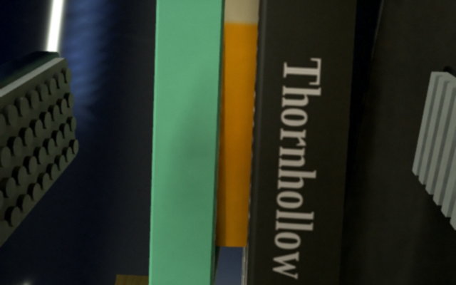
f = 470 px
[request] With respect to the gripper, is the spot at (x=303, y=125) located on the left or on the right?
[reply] Should be right.
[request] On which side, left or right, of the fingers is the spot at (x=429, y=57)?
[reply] Looks like right.
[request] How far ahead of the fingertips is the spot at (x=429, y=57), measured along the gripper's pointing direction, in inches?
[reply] 2.3 inches ahead.
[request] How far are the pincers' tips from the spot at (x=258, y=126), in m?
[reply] Something like 0.015 meters.
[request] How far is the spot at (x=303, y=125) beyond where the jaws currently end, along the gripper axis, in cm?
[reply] I'd say 1.1 centimeters.
